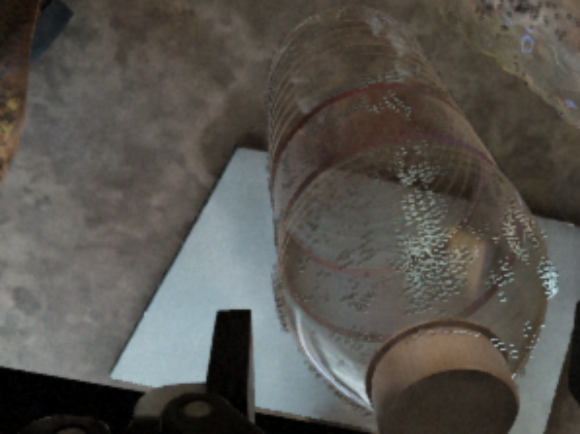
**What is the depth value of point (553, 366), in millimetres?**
roughly 399 mm

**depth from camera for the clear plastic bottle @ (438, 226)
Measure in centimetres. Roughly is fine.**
roughly 16 cm

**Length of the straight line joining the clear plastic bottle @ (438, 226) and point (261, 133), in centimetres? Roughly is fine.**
roughly 18 cm

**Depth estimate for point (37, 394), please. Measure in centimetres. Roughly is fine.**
roughly 26 cm

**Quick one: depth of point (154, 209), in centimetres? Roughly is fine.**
roughly 35 cm

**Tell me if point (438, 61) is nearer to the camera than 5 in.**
no

